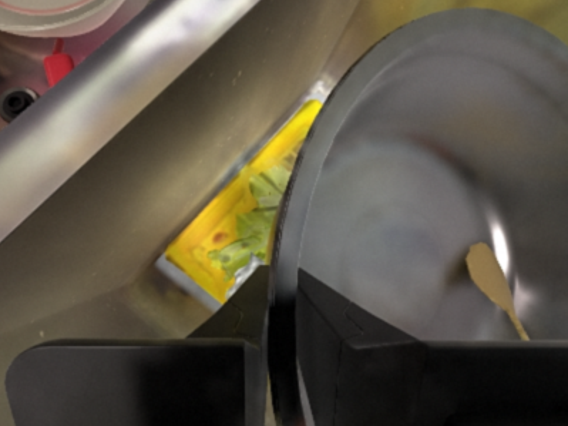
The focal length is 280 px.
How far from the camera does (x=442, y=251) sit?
8.18 inches

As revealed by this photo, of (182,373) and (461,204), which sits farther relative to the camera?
(461,204)

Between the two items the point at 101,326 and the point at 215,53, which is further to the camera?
the point at 101,326

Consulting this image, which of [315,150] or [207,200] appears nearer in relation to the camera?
[315,150]

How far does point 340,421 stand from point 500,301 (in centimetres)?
18.2

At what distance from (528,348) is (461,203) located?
20.9 centimetres

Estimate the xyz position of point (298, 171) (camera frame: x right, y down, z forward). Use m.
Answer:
(0.002, -0.012, 0.078)

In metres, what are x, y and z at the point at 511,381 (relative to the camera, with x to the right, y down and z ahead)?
(0.025, 0.019, 0.037)

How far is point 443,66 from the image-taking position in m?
0.14

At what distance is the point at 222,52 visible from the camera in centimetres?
10.1

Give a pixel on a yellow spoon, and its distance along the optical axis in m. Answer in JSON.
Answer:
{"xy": [480, 260], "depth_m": 0.214}

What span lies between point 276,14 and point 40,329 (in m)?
0.20

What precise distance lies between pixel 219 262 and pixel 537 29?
0.26m

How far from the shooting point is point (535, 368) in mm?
37

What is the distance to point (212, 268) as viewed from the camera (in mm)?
273

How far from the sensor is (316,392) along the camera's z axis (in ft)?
0.24

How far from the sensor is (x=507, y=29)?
0.13 m

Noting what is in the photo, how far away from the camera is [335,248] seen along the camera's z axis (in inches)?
6.64
